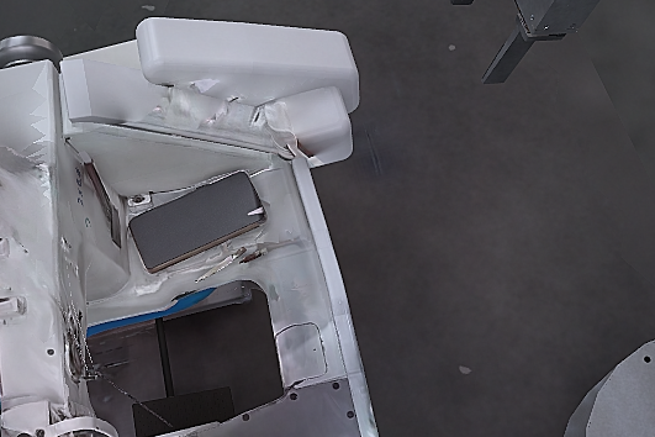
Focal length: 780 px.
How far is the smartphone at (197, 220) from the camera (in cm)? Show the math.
Real size ≈ 16.5 cm
Endpoints: (137, 248), (257, 194)
Size in pixels = √((257 − 137)² + (248 − 194)²) = 132 px
Depth = focal length × real size / size in pixels = 780 × 16.5 / 132 = 97.5 cm
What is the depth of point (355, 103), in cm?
105.5
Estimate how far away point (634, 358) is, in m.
1.37
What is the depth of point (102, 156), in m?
0.90
